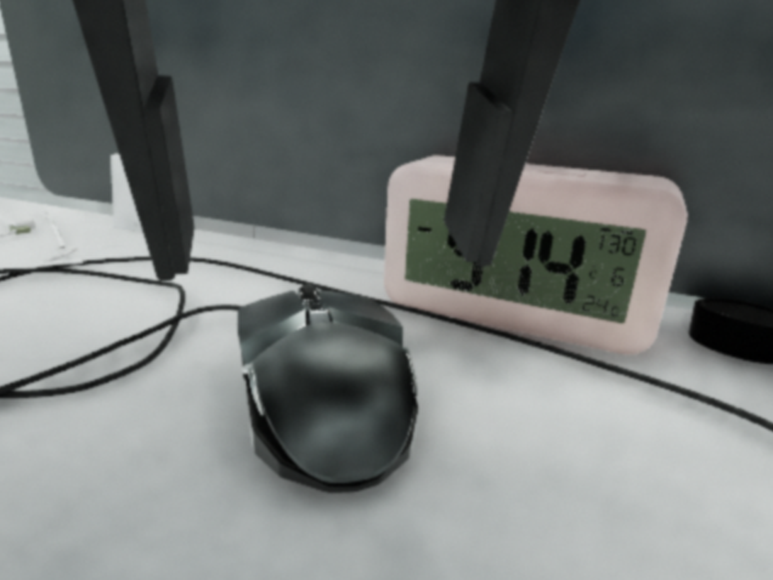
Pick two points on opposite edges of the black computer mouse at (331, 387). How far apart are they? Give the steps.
True size ≈ 5.8 cm
Edge pixels: (248, 399), (416, 376)
Size in the image = √((416 − 248)² + (399 − 376)²) = 170 px
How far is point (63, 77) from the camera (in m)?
0.390
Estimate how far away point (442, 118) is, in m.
0.297
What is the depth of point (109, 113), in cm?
10.3
